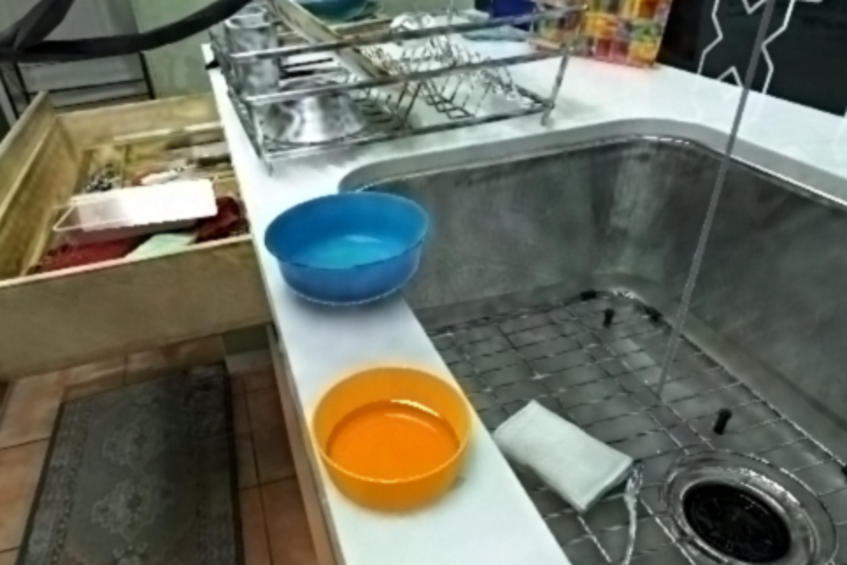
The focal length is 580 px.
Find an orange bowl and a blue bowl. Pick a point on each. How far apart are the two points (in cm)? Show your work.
Orange bowl: at (372, 443), depth ~ 28.6 cm
Blue bowl: at (321, 243), depth ~ 46.5 cm
Offset across the image ~ 12.8 cm
Depth offset = 46.5 - 28.6 = 17.9 cm
Straight-line distance = sqrt(offset across the image**2 + depth offset**2) = sqrt(12.8**2 + 17.9**2) = 22.0 cm
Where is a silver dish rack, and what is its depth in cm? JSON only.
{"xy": [239, 93], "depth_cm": 55.9}
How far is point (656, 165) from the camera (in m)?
0.690
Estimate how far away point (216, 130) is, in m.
1.240
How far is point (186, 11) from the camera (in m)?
1.239
